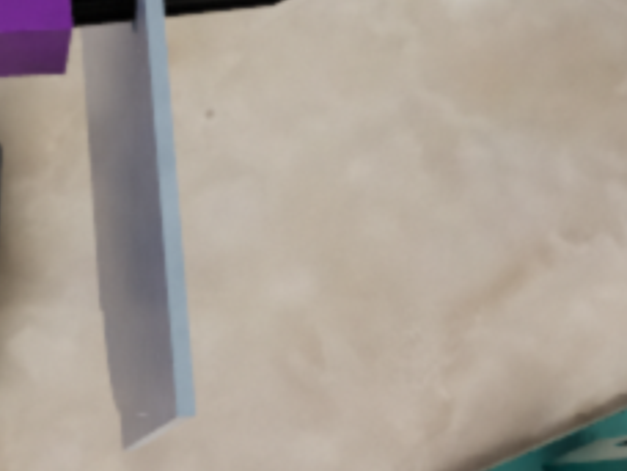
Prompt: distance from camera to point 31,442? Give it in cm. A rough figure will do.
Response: That's 36 centimetres.

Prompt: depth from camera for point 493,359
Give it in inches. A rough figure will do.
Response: That's 16 inches.

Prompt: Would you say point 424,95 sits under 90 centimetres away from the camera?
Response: yes

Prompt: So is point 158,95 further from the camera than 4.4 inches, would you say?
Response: yes

